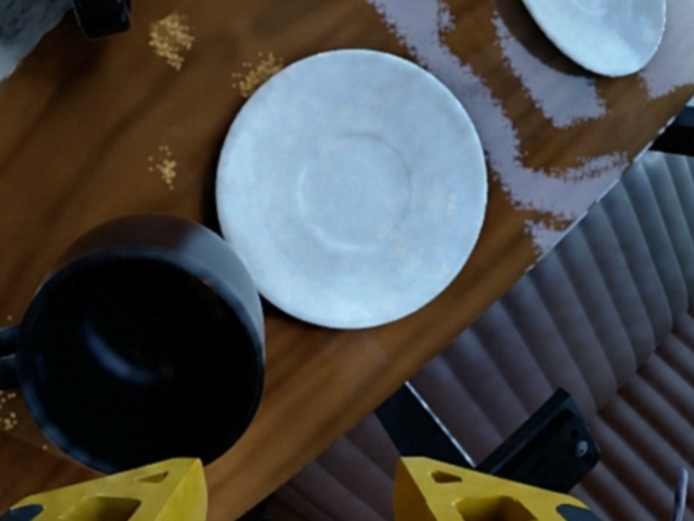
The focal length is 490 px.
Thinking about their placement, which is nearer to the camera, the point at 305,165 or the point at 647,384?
the point at 305,165

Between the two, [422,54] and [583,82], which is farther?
[583,82]

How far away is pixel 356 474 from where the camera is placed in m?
0.679

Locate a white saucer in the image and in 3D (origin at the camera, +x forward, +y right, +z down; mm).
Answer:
(362, 173), at (225, 7, -41)

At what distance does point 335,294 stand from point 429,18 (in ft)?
0.477

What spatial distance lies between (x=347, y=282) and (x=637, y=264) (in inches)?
28.53

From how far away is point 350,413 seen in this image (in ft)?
0.851

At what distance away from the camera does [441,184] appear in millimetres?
235

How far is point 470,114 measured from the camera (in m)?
0.238

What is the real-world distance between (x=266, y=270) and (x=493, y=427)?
2.126 ft

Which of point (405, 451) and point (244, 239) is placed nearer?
point (244, 239)

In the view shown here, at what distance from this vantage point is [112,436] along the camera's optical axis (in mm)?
167

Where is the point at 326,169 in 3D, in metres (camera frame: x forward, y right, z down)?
(0.220, -0.009, -0.042)

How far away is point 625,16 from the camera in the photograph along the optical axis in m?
0.245

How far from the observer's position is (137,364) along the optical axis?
0.692 ft

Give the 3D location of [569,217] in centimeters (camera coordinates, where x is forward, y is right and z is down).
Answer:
(27.1, 13.3, -2.9)

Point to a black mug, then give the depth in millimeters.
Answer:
(155, 363), 214 millimeters

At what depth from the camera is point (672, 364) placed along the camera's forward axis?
0.805 meters

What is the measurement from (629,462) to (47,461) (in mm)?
909
